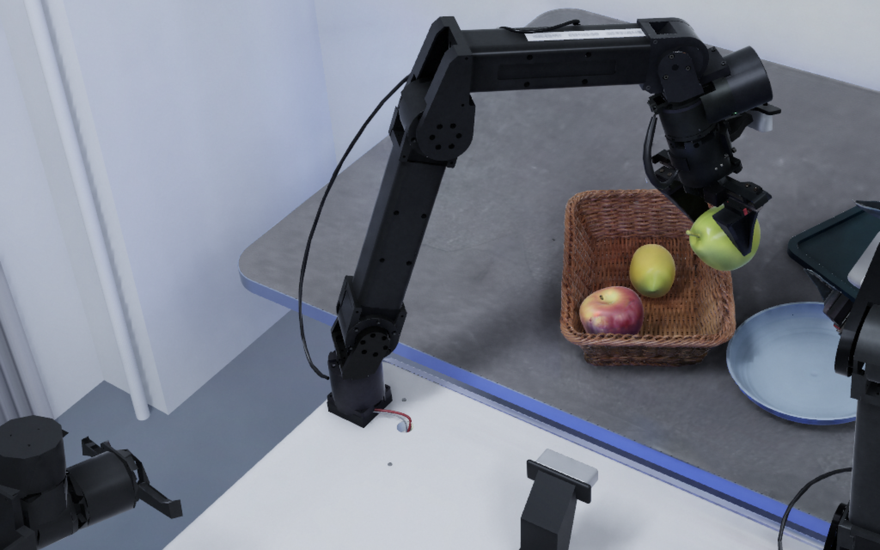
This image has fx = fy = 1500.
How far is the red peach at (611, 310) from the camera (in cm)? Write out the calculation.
Actual size ≈ 7.4 cm
Edge pixels: (579, 309), (643, 311)
Apparent size = √((643 - 579)² + (311 - 309)²) = 64 px
Depth = focal length · actual size / apparent size = 1500 · 7.4 / 64 = 173.4 cm
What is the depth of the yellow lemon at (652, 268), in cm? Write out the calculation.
Actual size ≈ 6.7 cm
Edge pixels: (652, 244), (652, 298)
Apparent size = 298 - 244 = 54 px
Depth = focal length · actual size / apparent size = 1500 · 6.7 / 54 = 186.1 cm
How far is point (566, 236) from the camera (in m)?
1.850
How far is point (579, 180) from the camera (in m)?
2.049
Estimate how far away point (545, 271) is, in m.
1.904
